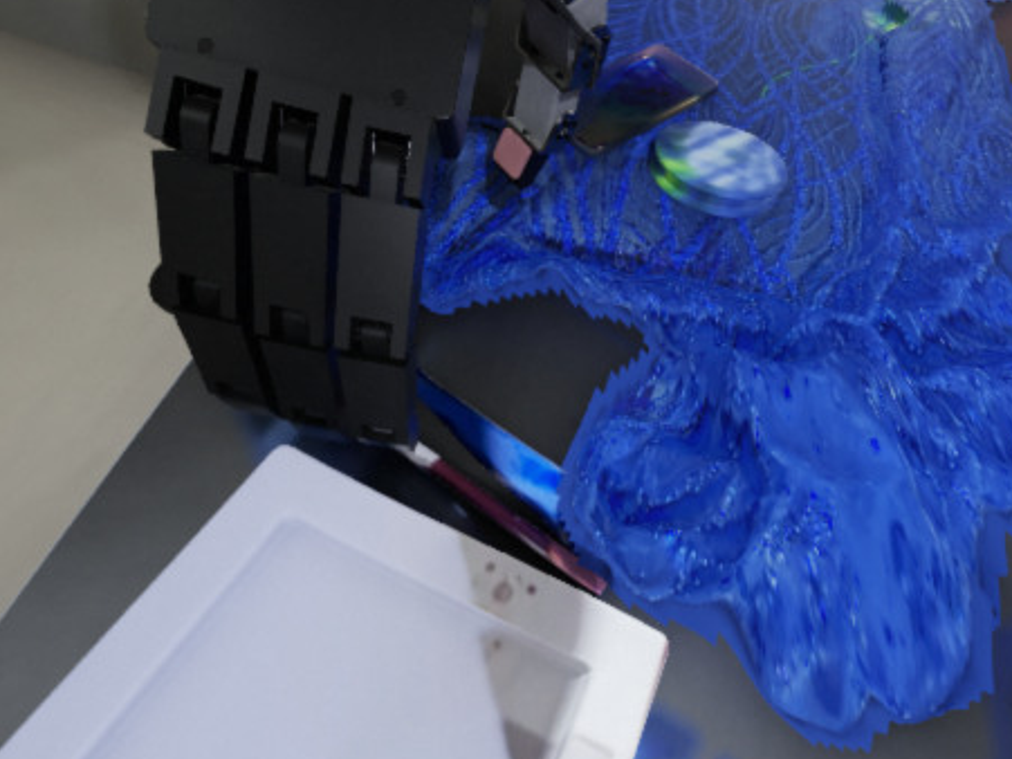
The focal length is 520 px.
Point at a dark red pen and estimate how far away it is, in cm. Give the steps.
Pixel: (479, 495)
Edge pixels: (431, 462), (603, 588)
Apparent size = √((603 - 431)² + (588 - 462)²) = 213 px
True size ≈ 11.7 cm
Distance = focal length · true size / apparent size = 520 · 11.7 / 213 = 28.6 cm
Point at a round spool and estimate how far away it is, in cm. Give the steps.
Pixel: (710, 165)
Edge pixels: (655, 148), (780, 190)
Apparent size = √((780 - 655)² + (190 - 148)²) = 132 px
True size ≈ 10.4 cm
Distance = focal length · true size / apparent size = 520 · 10.4 / 132 = 41.0 cm
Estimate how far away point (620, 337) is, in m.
0.358
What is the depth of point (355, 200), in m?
0.191
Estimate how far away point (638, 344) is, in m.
0.357
